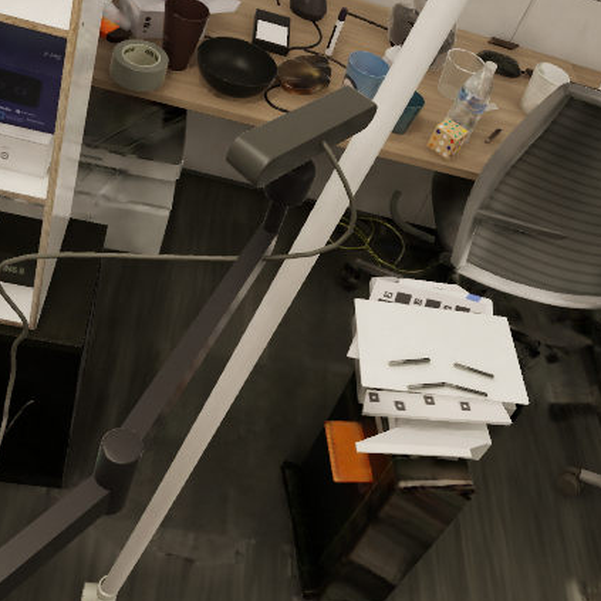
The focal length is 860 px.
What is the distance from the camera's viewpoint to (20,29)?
126.7 centimetres

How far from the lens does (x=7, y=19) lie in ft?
3.538

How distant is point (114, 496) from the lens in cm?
60.6

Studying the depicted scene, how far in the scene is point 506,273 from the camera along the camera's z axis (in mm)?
1945

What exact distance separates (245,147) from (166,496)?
92.4 centimetres

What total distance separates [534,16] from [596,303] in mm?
812

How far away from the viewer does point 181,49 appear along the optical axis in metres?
1.704

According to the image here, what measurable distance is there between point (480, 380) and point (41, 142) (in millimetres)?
838

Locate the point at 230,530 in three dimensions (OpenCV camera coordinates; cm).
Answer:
(-15.0, 49.6, 193.7)

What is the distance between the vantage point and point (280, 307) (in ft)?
3.583

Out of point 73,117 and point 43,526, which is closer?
point 43,526

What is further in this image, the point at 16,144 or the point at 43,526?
the point at 16,144

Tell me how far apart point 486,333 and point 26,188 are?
0.859 meters

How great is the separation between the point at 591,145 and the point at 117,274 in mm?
1270

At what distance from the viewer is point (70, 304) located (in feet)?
5.195

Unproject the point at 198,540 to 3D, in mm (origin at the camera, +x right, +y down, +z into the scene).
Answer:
(-217, 507, 1901)

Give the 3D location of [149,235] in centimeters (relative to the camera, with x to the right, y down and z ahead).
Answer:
(-40.3, -17.8, 232.0)

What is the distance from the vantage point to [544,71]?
2.048 metres

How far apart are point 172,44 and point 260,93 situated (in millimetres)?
200

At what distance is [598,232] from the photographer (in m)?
1.858
